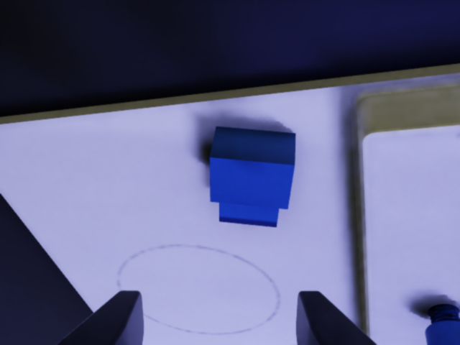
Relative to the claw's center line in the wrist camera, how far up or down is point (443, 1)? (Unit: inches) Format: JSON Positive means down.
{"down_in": -2.3}
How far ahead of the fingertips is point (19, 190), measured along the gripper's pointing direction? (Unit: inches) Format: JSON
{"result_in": 2.4}
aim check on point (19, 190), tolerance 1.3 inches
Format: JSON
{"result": false}
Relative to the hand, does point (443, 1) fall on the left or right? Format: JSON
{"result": "right"}
